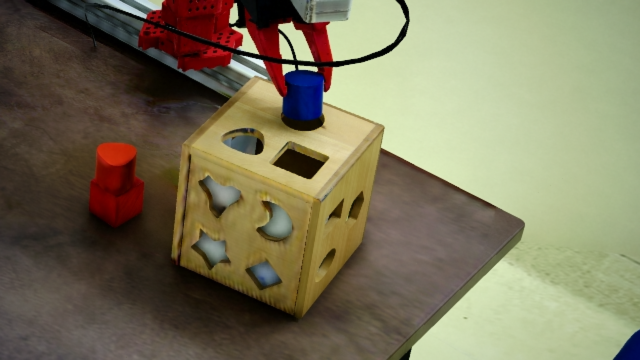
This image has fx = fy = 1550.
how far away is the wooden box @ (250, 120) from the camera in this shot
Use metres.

Approx. 1.41 metres

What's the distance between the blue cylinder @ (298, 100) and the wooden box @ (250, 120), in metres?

Approx. 0.05 metres

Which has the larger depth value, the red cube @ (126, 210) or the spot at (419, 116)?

The spot at (419, 116)

